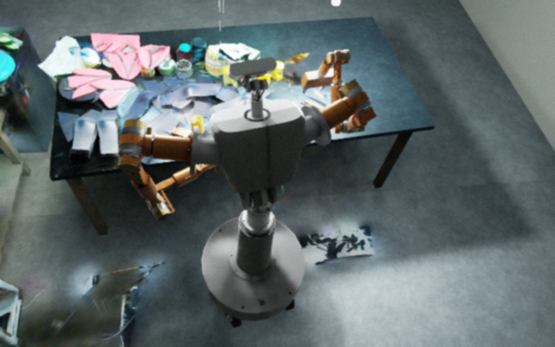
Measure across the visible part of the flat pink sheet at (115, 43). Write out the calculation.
Real size: about 26.6 cm
Edge pixels: (92, 42), (139, 44)
Size in the image = sqrt((139 - 92)^2 + (44 - 42)^2) = 47 px
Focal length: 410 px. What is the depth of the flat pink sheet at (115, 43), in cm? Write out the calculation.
Distance from the camera = focal length * real size / size in the image = 410 * 26.6 / 47 = 232.0 cm
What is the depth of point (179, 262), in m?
2.449
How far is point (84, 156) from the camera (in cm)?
190.1
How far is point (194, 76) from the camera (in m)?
2.309
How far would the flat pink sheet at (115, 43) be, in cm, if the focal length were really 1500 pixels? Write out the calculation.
Distance from the camera = focal length * real size / size in the image = 1500 * 26.6 / 47 = 848.9 cm
